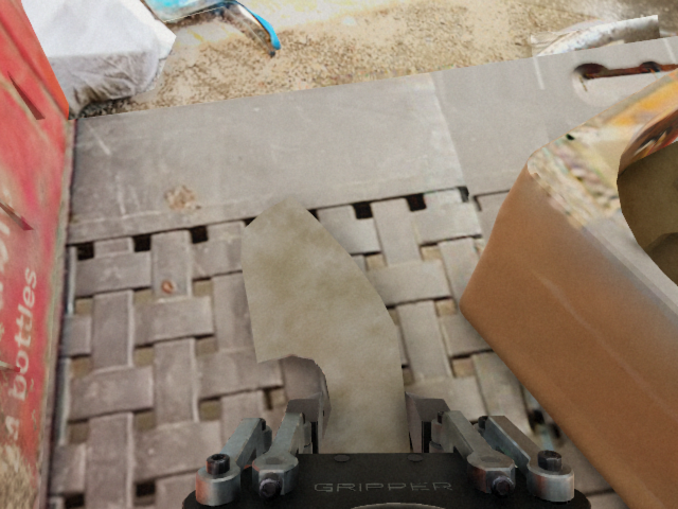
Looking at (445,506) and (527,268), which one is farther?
(527,268)

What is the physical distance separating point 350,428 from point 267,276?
3.32 inches

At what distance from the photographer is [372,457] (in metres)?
0.131

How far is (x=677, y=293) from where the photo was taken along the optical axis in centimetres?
13.0

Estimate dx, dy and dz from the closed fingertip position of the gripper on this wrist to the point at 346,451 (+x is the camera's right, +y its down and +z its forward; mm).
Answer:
(-8, 18, -18)

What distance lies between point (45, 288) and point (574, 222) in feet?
0.845

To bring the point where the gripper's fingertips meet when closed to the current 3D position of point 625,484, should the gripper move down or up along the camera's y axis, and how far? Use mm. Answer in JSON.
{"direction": "down", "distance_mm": 34}

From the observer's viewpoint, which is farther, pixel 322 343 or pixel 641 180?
pixel 322 343

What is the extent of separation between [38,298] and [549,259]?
24.5cm

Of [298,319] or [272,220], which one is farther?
[272,220]

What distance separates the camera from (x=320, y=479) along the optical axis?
0.119 metres

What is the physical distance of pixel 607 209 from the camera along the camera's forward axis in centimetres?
14.1

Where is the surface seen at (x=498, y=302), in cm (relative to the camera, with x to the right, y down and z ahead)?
(7.2, 2.2, 21.7)

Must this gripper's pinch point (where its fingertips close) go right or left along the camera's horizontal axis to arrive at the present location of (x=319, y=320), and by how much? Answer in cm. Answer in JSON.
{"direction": "left", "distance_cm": 2.1}

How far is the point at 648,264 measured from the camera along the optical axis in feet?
0.438

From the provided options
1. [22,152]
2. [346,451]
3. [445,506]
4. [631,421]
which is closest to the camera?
[445,506]

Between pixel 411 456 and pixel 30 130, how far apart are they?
0.261 metres

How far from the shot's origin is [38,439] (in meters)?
0.231

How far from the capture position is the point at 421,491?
0.113m

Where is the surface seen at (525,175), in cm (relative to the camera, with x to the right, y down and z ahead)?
(5.9, -2.5, 15.0)

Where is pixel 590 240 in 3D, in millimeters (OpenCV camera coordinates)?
(74, -4, 141)

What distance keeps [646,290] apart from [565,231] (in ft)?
0.090

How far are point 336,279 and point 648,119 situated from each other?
0.145 meters

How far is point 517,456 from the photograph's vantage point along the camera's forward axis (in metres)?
0.123

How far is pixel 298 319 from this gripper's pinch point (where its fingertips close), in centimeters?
4.8

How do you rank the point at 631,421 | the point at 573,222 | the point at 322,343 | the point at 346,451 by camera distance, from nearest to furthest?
1. the point at 573,222
2. the point at 631,421
3. the point at 346,451
4. the point at 322,343

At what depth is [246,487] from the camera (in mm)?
115
